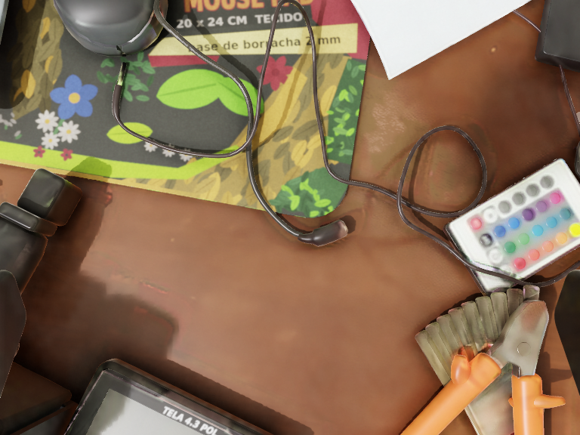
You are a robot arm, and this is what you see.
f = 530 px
The camera sees the thin cable at (117, 116) at a depth of 33 cm.
The range from the camera to the orange pliers at (528, 317) is 30 cm.
Of the point at (30, 57) and the point at (174, 434), the one with the larger depth is the point at (30, 57).
Measured in 3D, the distance from the orange pliers at (528, 317) to the thin cable at (117, 116) is 27 cm.
